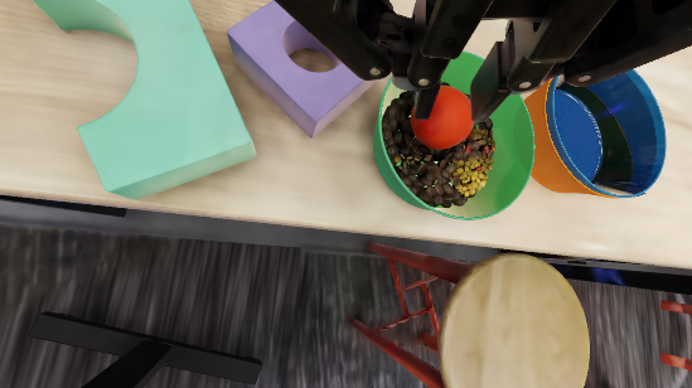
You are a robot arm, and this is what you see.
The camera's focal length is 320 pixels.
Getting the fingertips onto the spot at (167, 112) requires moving 15.2 cm left, 0.2 cm down and 0.7 cm forward.
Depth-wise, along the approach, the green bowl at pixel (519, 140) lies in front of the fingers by 7.8 cm.
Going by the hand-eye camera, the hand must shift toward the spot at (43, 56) up.
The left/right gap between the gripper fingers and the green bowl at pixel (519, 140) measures 7.0 cm right.
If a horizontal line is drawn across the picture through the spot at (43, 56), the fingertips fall below it.
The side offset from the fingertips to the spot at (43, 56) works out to 24.0 cm left.
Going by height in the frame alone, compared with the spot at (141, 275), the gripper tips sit higher.
